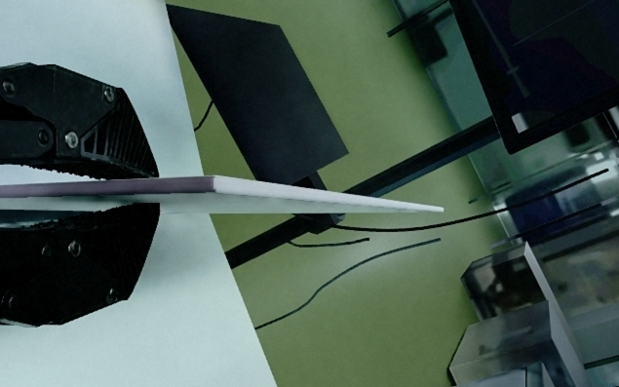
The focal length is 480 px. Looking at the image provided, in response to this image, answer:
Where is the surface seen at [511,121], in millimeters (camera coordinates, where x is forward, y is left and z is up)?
(409, -170, 61)

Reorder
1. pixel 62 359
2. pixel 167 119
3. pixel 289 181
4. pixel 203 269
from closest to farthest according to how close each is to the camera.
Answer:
pixel 62 359, pixel 167 119, pixel 203 269, pixel 289 181

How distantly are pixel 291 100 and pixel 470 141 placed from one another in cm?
31.0

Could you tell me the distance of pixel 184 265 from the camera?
61.8 centimetres

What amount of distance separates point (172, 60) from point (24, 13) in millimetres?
182

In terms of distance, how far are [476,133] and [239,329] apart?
0.433 meters

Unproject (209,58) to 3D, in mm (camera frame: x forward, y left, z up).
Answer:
(669, 139, 188)

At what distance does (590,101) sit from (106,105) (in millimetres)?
350

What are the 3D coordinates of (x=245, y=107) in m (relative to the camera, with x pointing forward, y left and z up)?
(0.692, 0.092, 0.123)

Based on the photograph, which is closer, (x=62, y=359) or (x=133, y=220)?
(x=133, y=220)

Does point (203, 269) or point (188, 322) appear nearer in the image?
point (188, 322)

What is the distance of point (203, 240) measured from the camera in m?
0.671

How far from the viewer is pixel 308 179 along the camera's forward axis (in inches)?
30.79

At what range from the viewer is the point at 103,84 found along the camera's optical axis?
0.148 meters

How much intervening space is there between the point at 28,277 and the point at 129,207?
0.075m

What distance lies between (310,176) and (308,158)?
3.2cm

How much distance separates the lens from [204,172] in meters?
2.082

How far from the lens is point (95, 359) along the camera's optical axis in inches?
18.05

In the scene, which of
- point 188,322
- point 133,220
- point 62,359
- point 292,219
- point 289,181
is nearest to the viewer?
point 133,220

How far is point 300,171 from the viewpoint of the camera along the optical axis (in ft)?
2.458

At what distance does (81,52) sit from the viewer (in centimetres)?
42.8

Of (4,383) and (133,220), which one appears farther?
(4,383)

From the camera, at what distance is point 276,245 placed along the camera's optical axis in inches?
33.46
